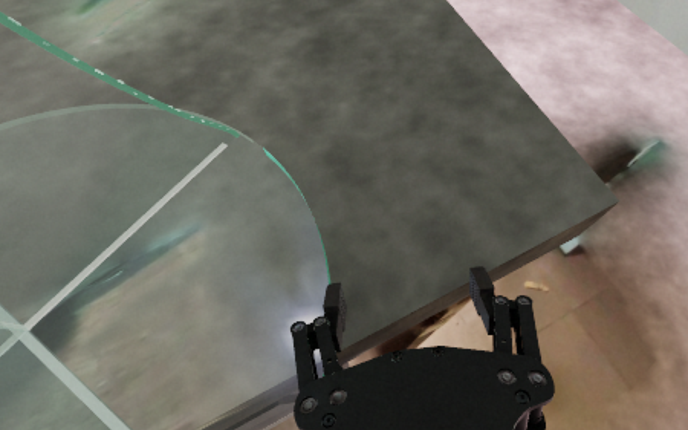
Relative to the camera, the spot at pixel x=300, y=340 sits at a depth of 5.6 inches.
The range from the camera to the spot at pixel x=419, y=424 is 3.8 inches.
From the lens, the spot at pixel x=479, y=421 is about 3.6 inches away.
